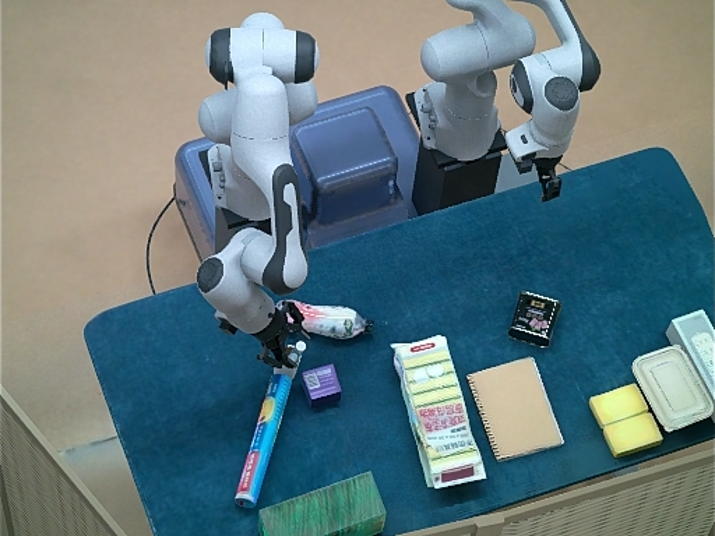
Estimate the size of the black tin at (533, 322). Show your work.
True size ≈ 10.6 cm
Opposite edges: (528, 343), (541, 296)
Apparent size = √((541 − 528)² + (343 − 296)²) = 49 px
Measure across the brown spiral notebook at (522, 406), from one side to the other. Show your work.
True size ≈ 15.2 cm
Opposite edges: (481, 422), (547, 398)
Apparent size = √((547 − 481)² + (422 − 398)²) = 70 px
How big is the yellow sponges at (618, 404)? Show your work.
True size ≈ 11.4 cm
Opposite edges: (593, 415), (642, 395)
Apparent size = √((642 − 593)² + (415 − 395)²) = 53 px
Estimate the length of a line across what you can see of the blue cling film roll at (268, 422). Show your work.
True size ≈ 29.7 cm
Opposite edges: (243, 506), (283, 374)
Apparent size = √((283 − 243)² + (506 − 374)²) = 138 px
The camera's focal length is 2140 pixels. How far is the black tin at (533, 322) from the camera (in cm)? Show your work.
Depth = focal length × true size ÷ apparent size = 2140 × 10.6 ÷ 49 = 462.9 cm
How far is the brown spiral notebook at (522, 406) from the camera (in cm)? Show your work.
Depth = focal length × true size ÷ apparent size = 2140 × 15.2 ÷ 70 = 464.7 cm
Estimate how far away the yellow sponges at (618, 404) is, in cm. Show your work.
Depth = focal length × true size ÷ apparent size = 2140 × 11.4 ÷ 53 = 460.3 cm
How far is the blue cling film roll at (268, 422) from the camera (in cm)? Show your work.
Depth = focal length × true size ÷ apparent size = 2140 × 29.7 ÷ 138 = 460.6 cm
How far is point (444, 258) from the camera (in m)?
4.724
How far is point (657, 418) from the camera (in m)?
4.556
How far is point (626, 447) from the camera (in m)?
4.483
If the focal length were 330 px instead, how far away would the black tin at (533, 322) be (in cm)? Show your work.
Depth = focal length × true size ÷ apparent size = 330 × 10.6 ÷ 49 = 71.4 cm
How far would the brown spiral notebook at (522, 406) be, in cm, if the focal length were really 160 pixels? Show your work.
Depth = focal length × true size ÷ apparent size = 160 × 15.2 ÷ 70 = 34.7 cm
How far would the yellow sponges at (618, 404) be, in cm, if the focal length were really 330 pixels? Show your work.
Depth = focal length × true size ÷ apparent size = 330 × 11.4 ÷ 53 = 71.0 cm
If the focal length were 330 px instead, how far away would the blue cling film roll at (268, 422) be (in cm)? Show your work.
Depth = focal length × true size ÷ apparent size = 330 × 29.7 ÷ 138 = 71.0 cm
